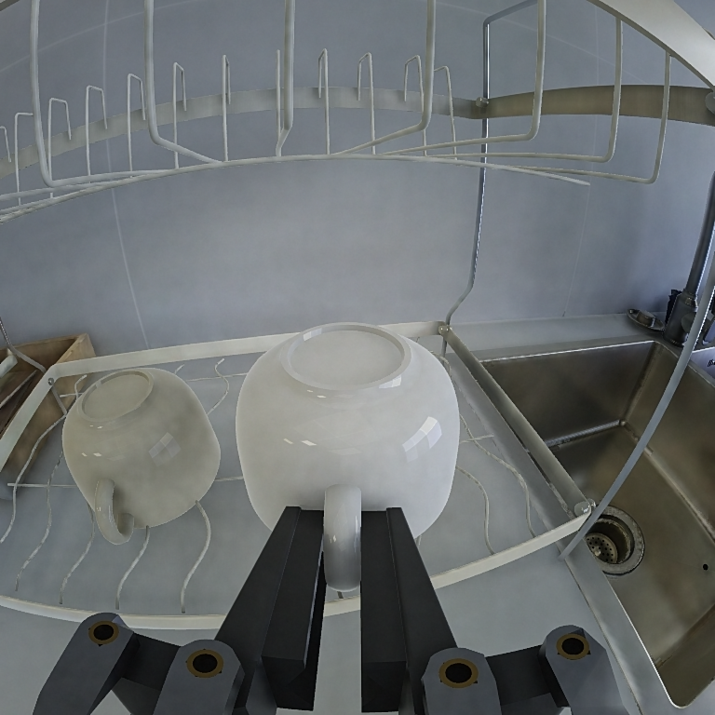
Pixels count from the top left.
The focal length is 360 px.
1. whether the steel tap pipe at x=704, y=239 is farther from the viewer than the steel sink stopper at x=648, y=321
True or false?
False.
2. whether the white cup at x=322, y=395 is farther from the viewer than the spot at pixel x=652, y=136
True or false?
False.
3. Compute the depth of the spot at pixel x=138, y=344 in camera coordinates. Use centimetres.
~39.9cm.
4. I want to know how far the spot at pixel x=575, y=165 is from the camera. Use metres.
~0.371m.
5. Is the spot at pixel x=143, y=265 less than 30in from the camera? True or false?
True.
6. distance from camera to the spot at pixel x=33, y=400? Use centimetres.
~23.0cm.
